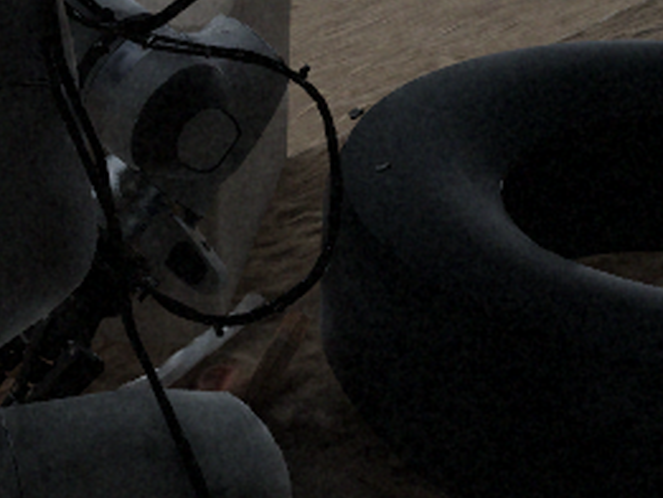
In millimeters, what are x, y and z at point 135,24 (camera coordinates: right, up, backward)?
(-116, 133, -1063)

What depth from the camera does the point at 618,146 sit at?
1823mm

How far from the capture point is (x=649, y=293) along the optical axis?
1.321 m

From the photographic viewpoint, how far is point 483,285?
1.330m

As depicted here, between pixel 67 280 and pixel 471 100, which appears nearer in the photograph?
pixel 67 280

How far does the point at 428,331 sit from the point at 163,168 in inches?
9.53

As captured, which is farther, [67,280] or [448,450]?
[448,450]

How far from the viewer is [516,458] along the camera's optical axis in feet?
4.332

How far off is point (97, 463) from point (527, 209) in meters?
1.081

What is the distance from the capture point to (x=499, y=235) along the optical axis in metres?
1.395

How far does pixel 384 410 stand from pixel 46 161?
0.691 m

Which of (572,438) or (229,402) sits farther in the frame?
(572,438)

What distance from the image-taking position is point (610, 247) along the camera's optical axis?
1769 mm

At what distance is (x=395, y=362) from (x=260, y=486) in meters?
0.597

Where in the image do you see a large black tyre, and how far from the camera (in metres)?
(473, 354), 1.312 metres

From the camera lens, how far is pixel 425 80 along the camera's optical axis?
167.9cm

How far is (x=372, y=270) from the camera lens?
1.397 m

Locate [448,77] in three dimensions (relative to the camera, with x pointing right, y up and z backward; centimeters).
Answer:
(10.8, 15.9, -167.3)
